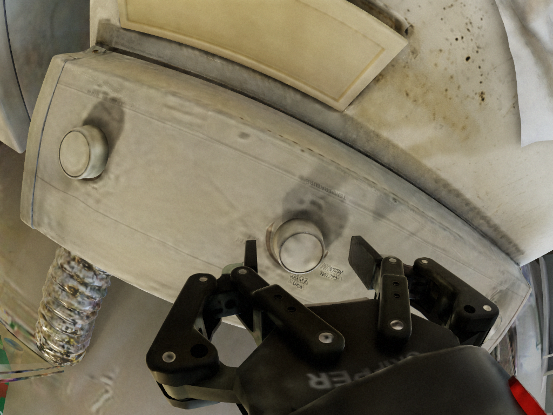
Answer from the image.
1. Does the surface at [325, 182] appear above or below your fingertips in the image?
above
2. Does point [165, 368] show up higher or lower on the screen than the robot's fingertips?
lower
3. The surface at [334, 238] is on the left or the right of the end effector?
right
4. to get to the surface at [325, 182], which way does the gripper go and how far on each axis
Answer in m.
right 0.018 m; up 0.042 m; forward 0.016 m
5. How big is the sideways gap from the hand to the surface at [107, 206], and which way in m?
left 0.153 m
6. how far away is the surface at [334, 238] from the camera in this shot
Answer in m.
approximately 0.189 m
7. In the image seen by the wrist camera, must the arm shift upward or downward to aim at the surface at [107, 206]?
up
